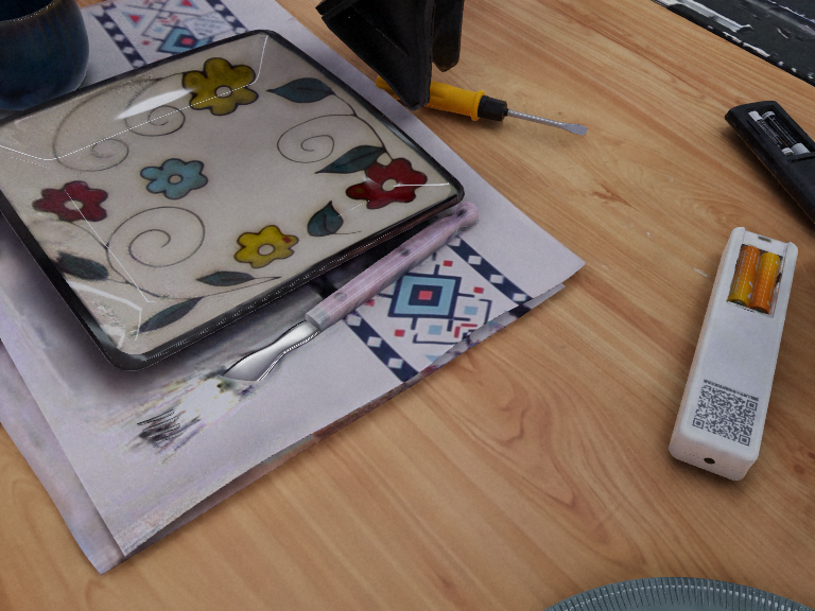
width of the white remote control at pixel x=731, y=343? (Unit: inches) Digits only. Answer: 1.5
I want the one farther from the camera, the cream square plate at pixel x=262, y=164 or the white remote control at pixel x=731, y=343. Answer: cream square plate
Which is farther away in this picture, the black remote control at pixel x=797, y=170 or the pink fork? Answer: black remote control
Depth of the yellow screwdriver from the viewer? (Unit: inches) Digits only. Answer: 22.0
